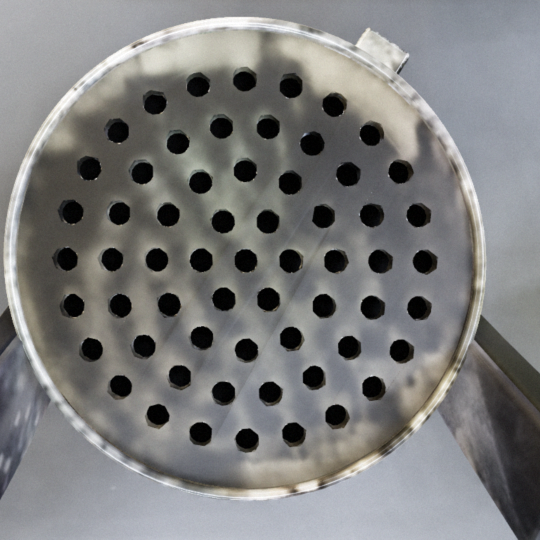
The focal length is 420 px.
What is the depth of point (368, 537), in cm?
15.6
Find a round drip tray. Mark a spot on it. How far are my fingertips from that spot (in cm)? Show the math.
Where the fingertips would meet: at (241, 317), depth: about 10.4 cm
Round drip tray: at (164, 290), depth: about 8.0 cm
Forward = object depth - fingertip depth = 8.0 - 10.4 = -2.4 cm
Right of the fingertips: about -1.6 cm
Down from the fingertips: about -0.8 cm
Distance = sqrt(forward^2 + right^2 + down^2) = sqrt((-2.4)^2 + (-1.6)^2 + (-0.8)^2) = 3.0 cm
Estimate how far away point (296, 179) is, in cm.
8.6
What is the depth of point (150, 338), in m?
0.086
